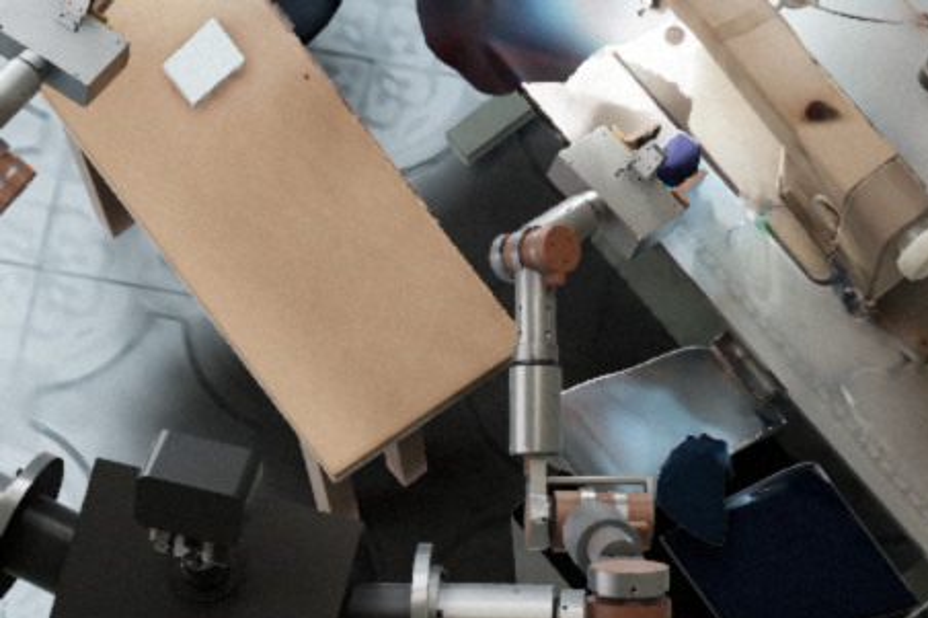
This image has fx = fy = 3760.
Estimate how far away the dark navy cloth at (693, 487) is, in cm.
445.8
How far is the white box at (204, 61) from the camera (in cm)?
481.9
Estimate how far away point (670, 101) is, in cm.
451.7
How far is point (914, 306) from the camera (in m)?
4.452
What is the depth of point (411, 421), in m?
4.661
